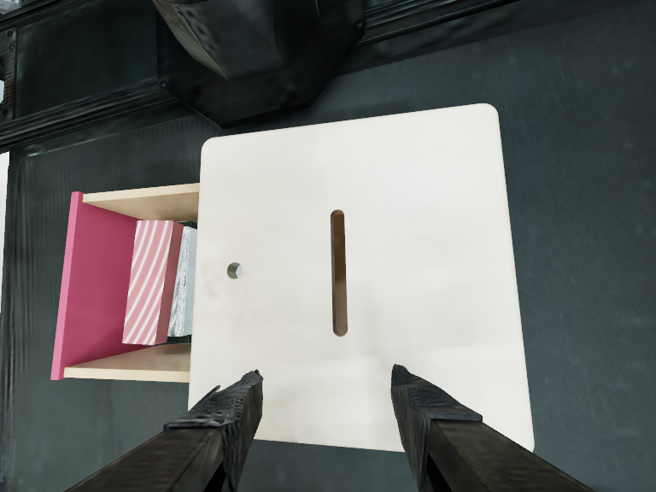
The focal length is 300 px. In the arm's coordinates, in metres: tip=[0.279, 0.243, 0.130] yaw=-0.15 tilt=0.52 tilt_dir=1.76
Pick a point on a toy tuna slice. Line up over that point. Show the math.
Toy tuna slice: pixel (146, 295)
Going straight down, the gripper lands at: (340, 355)
Error right in the image ≈ -0.121 m
Error up in the image ≈ 0.026 m
Image right, in the arm's axes = (cos(yaw), sin(yaw)) = (cos(-0.15), sin(-0.15)) = (0.989, -0.149)
Image up, in the arm's axes = (-sin(yaw), cos(yaw)) = (0.149, 0.989)
Move = error right * image right + error up * image up = -0.121 * (0.989, -0.149) + 0.026 * (0.149, 0.989) = (-0.116, 0.044) m
Goal = tip + move = (0.279, 0.243) + (-0.116, 0.044) = (0.163, 0.287) m
Distance to move = sqrt((-0.116)^2 + 0.044^2) = 0.124 m
Already lined up (within 0.02 m)? 0.124 >= 0.02, so no
